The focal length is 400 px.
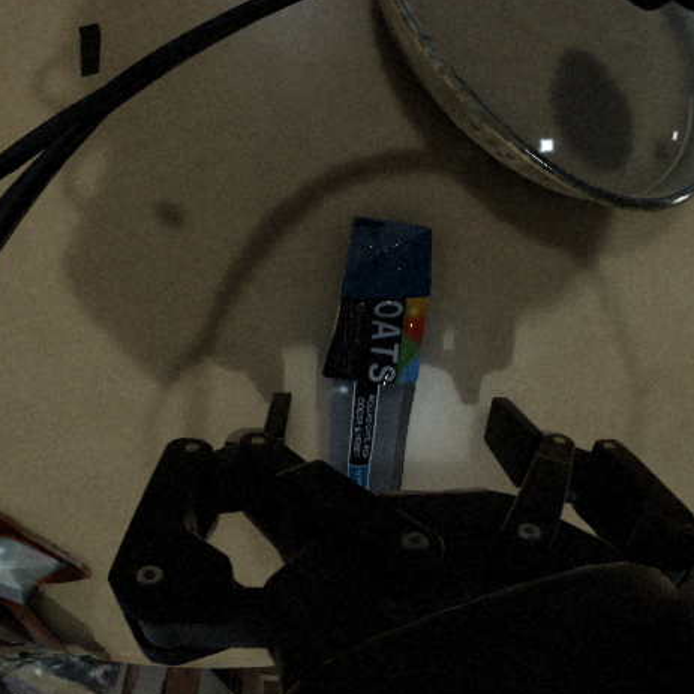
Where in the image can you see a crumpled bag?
(78, 681)

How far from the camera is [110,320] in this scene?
0.518 ft

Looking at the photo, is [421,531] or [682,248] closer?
[421,531]

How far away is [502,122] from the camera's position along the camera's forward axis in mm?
117

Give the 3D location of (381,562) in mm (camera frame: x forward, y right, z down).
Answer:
(69, 7, 42)

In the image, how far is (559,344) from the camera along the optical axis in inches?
7.03

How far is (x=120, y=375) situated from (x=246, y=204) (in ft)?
0.322

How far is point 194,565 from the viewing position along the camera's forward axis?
6.6cm

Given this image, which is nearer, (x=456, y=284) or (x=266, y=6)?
(x=266, y=6)

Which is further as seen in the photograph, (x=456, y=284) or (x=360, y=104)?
(x=456, y=284)

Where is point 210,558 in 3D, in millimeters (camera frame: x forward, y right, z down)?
(66, -26, 41)

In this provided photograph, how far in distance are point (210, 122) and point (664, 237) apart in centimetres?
23.7

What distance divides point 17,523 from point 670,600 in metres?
0.318

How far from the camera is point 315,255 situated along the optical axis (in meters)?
0.158

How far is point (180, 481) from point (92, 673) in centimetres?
31.6

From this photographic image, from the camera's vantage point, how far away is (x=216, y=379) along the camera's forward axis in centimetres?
17.0

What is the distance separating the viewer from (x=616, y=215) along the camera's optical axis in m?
0.162

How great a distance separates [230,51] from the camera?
0.427 feet
